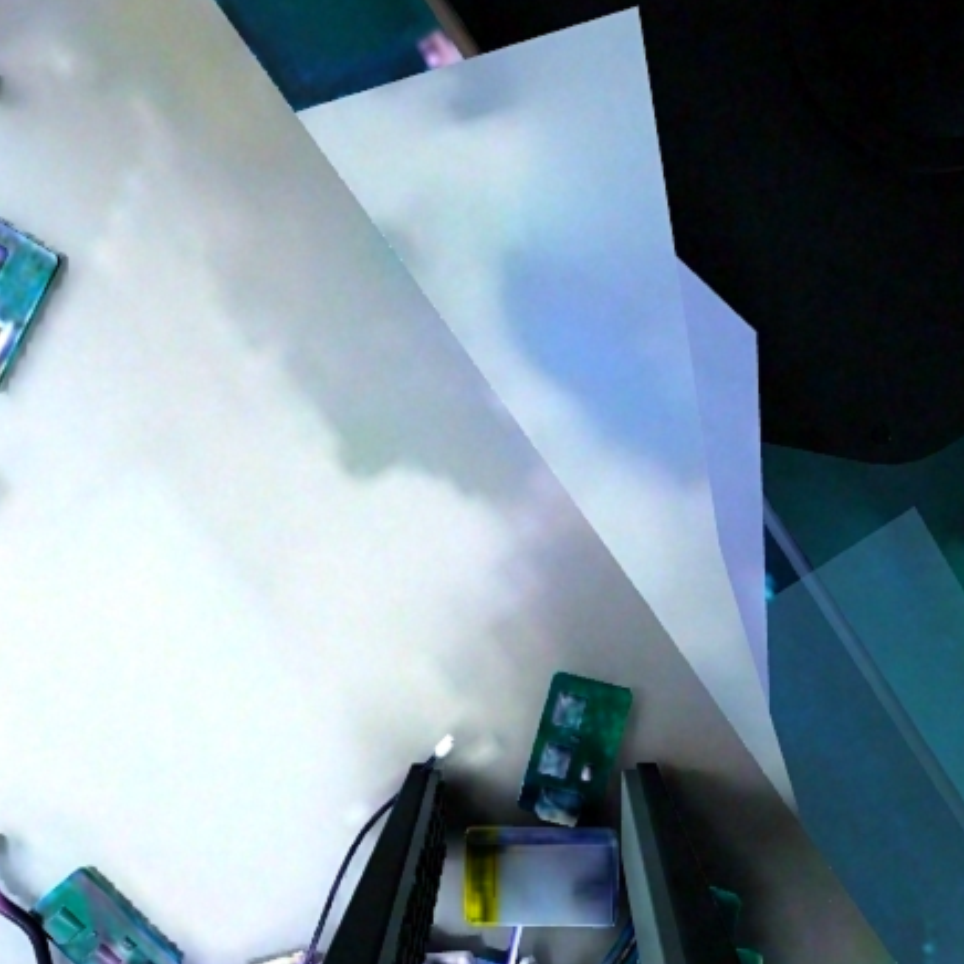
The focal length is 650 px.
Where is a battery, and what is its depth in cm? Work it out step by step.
Position in the image: (547, 858)
Opposite edges: (464, 876), (618, 876)
Size in the image = 618 - 464 = 154 px
Actual size ≈ 3.3 cm
Distance = focal length * actual size / size in the image = 650 * 3.3 / 154 = 13.9 cm
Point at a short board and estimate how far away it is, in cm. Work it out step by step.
Position in the image: (571, 774)
Opposite edges: (554, 822), (594, 679)
Size in the image = sqrt((594 - 554)^2 + (822 - 679)^2) = 148 px
Actual size ≈ 3.2 cm
Distance = focal length * actual size / size in the image = 650 * 3.2 / 148 = 14.1 cm
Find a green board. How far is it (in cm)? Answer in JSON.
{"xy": [120, 958], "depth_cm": 14.5}
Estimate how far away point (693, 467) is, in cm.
13.5
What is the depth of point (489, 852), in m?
0.138
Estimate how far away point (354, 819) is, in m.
0.143
